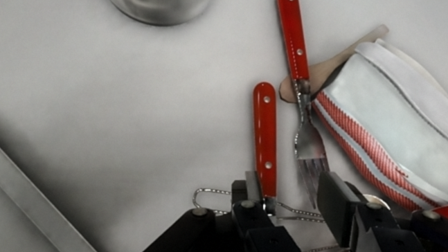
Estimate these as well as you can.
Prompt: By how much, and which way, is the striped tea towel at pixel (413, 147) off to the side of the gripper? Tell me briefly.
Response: Probably 10.1 cm right.

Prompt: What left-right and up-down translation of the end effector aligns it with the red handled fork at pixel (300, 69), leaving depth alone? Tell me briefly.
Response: 2.5 cm right and 5.4 cm up, then it's aligned.

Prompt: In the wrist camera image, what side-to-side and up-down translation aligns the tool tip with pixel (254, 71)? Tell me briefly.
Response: Jog 1.0 cm left and 5.2 cm up.

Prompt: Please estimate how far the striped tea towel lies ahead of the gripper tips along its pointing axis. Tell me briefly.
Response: Still 6.2 cm.

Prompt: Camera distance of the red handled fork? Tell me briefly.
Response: Looks like 24.8 cm.

